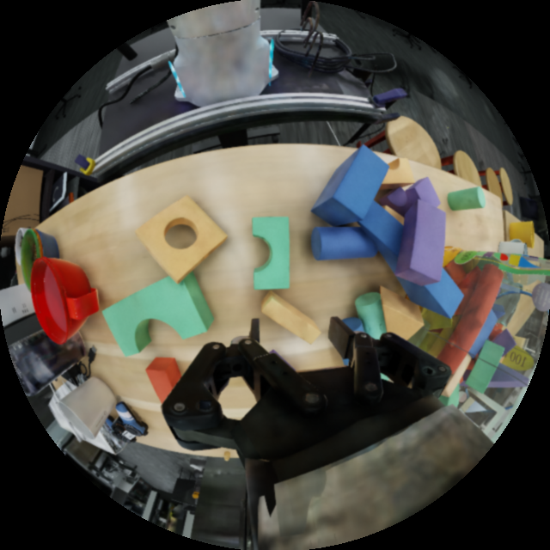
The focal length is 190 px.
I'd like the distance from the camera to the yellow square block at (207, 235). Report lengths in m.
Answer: Approx. 0.199 metres.
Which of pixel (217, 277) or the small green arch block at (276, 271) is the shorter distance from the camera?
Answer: The small green arch block at (276, 271).
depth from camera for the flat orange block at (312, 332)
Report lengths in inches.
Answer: Approx. 8.3 inches.
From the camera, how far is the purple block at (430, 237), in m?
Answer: Approx. 0.134 metres.
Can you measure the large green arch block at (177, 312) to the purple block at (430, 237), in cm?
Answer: Approx. 27.4 centimetres.
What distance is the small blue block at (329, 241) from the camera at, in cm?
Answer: Approx. 19.4 centimetres.
